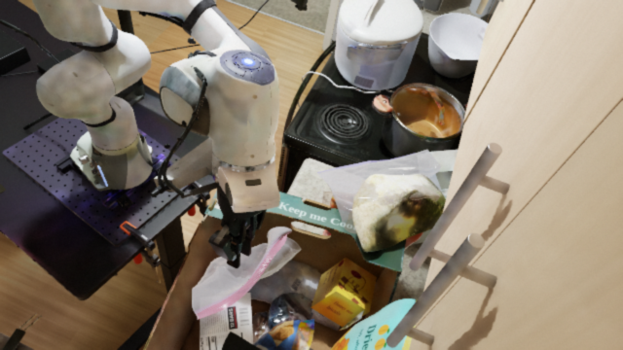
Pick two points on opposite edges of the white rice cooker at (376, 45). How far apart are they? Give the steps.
Actual size ≈ 25.2 cm
Endpoints: (336, 45), (416, 45)
Apparent size = 416 - 336 = 80 px
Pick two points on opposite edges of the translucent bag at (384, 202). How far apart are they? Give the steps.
Actual size ≈ 22.2 cm
Endpoints: (339, 212), (440, 191)
Apparent size = sqrt((440 - 339)^2 + (212 - 191)^2) = 103 px
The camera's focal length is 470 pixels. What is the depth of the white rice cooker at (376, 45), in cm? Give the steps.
Distance = focal length * actual size / apparent size = 470 * 25.2 / 80 = 148.1 cm
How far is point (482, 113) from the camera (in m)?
0.635
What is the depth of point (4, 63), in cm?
145.5
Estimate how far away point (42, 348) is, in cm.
180.3
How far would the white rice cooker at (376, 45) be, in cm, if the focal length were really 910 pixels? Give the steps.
Distance = focal length * actual size / apparent size = 910 * 25.2 / 80 = 286.6 cm
